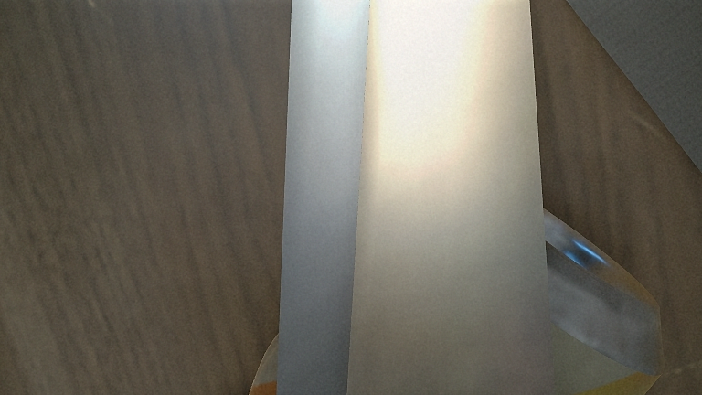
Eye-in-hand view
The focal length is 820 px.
What depth would a depth sensor at the camera report for the surface at (x=179, y=325), in centimetres? Roughly is fine. Write numbers in words.
=> Twenty-three centimetres
Tell me how far into the scene the surface at (x=23, y=246) sits, measured from the camera. Report lengths in centimetres. Roughly is fine. Write numbers in words.
=> Twenty-two centimetres
Give me the range from the camera to the surface at (x=680, y=162). Report lengths in centimetres. Roughly is fine. Write numbers in words.
=> Twenty-one centimetres
distance from camera to the surface at (x=272, y=198), in centimetres? Roughly is fine. Write numbers in words.
=> Twenty-one centimetres
Range to the surface at (x=458, y=29), in centimetres? Roughly is fine. Write numbers in words.
=> Five centimetres
Find the distance between the surface at (x=665, y=180) and the camera. Report lengths in centimetres. Roughly is fine. Write numbers in words.
=> Twenty-one centimetres
